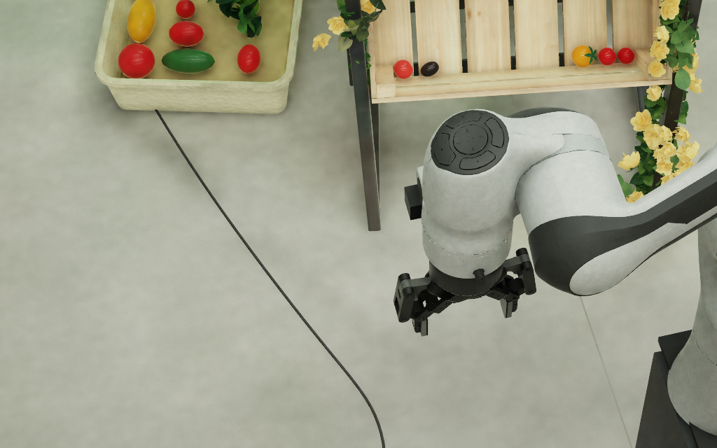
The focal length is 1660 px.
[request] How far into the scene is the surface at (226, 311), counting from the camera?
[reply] The surface at (226, 311) has a depth from the camera of 2.71 metres.
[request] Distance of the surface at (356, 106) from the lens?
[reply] The camera is separated from the surface at (356, 106) by 2.48 metres.
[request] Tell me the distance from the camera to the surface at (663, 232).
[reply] Seen from the camera, the surface at (663, 232) lies at a depth of 1.49 metres.
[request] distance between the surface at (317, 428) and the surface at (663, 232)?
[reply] Taking depth into account, the surface at (317, 428) and the surface at (663, 232) are 1.19 metres apart.
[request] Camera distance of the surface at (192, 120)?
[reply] The distance between the camera and the surface at (192, 120) comes out to 2.93 metres.
